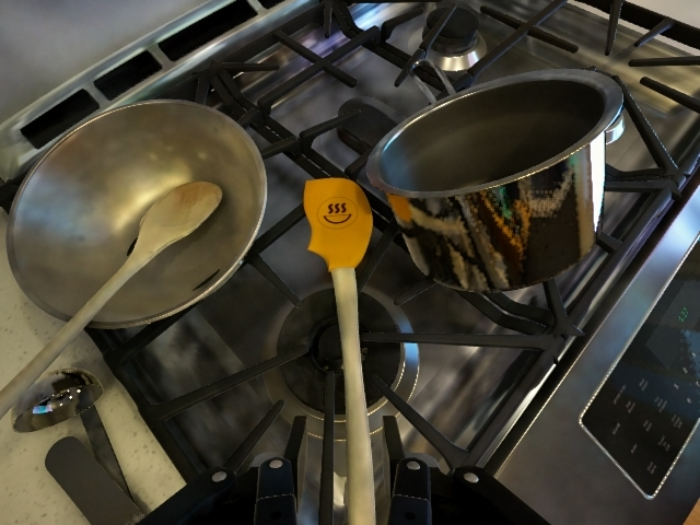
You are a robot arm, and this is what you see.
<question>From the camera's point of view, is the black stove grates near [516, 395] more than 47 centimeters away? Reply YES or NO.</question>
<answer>NO</answer>
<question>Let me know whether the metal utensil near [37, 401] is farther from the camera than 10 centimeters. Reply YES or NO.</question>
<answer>YES</answer>
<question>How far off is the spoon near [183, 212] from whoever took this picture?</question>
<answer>Roughly 31.1 centimeters.</answer>
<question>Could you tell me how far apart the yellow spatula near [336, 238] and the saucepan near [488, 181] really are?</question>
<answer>The distance is about 17.2 centimeters.</answer>
